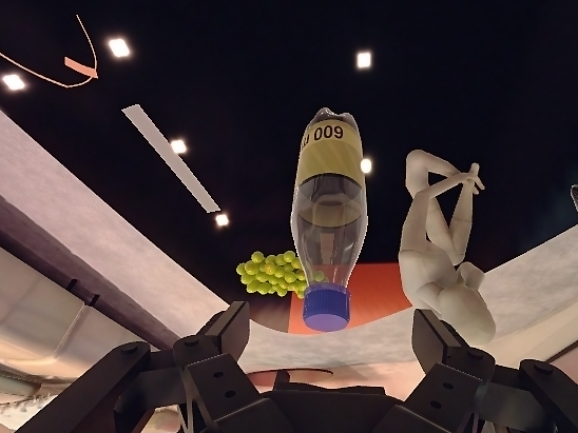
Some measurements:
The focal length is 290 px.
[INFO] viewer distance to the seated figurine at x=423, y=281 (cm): 26.6
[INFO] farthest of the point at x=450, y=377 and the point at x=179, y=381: point at x=179, y=381
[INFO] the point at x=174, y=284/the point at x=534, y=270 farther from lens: point at x=174, y=284
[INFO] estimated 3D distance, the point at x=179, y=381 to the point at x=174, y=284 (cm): 146.0
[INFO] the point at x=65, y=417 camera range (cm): 7.0
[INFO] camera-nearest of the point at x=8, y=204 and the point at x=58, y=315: point at x=8, y=204
